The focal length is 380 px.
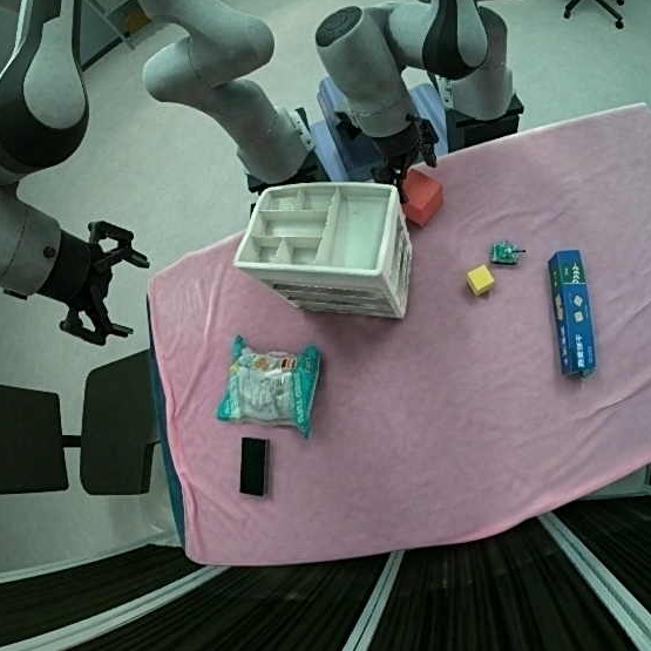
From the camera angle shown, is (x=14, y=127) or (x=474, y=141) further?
(x=474, y=141)

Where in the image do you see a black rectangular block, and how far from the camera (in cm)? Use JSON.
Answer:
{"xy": [258, 486], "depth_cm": 66.9}

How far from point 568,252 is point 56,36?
75.5cm

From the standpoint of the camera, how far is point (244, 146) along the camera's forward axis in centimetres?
71.4

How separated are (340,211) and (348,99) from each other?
0.553ft

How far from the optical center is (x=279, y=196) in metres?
0.589

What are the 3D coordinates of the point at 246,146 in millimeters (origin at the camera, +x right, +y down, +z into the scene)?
(-161, -368, 712)

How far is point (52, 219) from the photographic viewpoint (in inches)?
12.06

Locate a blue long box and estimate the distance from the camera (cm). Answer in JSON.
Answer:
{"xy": [568, 276], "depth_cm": 55.7}

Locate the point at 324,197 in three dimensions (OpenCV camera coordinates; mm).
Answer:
(-1, -197, 565)

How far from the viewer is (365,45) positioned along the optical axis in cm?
35.8

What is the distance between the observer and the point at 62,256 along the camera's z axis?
0.316m

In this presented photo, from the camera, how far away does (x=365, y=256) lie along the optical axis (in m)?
0.524

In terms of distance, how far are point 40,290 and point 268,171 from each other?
593mm

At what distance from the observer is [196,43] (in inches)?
18.39

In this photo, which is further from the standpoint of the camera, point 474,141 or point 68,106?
point 474,141

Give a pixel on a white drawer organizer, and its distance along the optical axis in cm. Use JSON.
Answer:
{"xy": [307, 262], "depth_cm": 55.0}

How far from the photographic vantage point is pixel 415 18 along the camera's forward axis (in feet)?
1.129

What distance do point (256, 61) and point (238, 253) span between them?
1.061 feet

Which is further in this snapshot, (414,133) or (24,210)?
(414,133)
